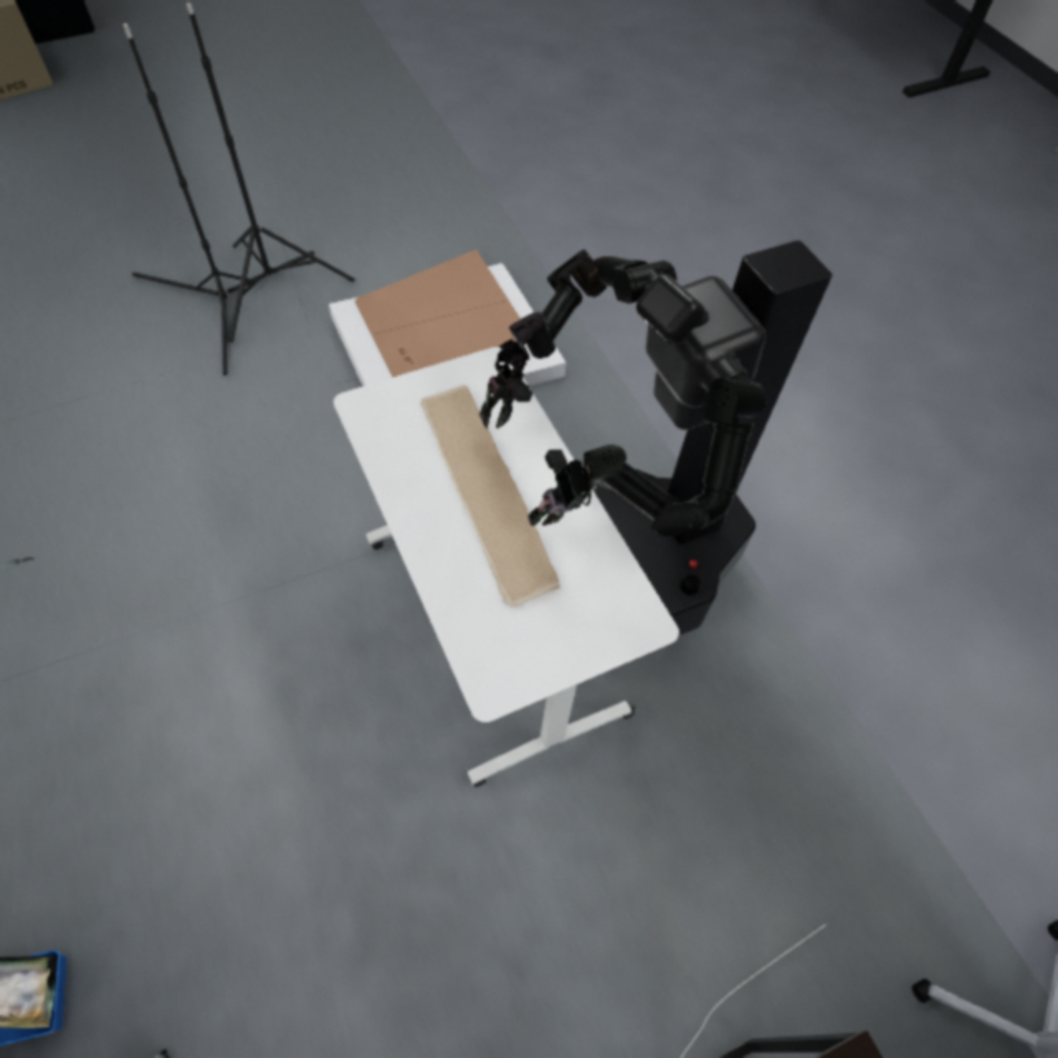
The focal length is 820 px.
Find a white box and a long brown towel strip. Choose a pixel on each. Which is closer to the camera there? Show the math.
White box: at (351, 314), depth ≈ 380.6 cm
Long brown towel strip: at (448, 410), depth ≈ 260.0 cm
Compare the depths: 260.0 < 380.6
Answer: long brown towel strip
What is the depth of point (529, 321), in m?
2.323
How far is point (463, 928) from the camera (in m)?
2.532
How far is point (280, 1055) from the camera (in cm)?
234.2
